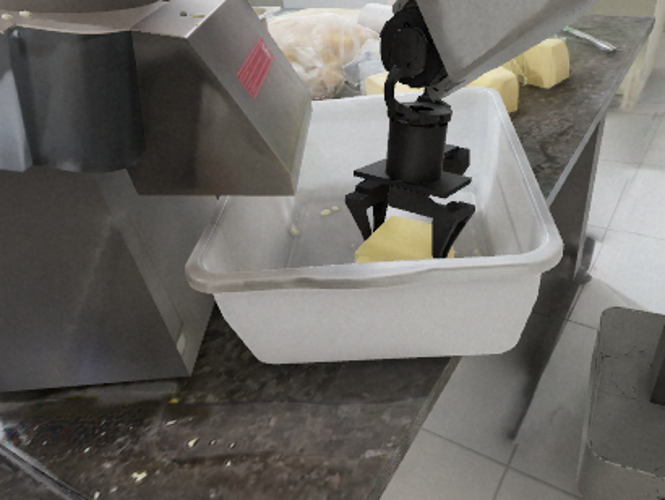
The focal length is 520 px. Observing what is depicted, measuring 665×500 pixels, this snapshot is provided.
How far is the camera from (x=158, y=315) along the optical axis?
522 mm

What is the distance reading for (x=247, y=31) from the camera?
500 millimetres

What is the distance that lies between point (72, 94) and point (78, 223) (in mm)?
121

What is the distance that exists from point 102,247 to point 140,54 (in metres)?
0.173

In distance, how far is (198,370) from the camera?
0.598 metres

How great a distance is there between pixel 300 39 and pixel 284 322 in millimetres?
929

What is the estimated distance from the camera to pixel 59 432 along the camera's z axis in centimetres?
56.1

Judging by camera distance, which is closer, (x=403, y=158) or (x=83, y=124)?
(x=83, y=124)

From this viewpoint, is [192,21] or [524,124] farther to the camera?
[524,124]

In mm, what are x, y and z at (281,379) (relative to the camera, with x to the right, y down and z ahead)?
(-54, 140, 568)

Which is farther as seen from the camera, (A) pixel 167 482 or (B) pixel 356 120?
(B) pixel 356 120

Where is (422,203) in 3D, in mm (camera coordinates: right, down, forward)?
(88, -45, 496)

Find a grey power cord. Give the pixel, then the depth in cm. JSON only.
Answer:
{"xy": [0, 450], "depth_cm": 51.8}

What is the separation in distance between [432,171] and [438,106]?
0.067m

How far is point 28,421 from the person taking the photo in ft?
1.906

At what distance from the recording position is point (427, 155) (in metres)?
0.488

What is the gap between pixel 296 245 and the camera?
0.755m

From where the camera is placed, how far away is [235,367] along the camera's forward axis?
0.592m
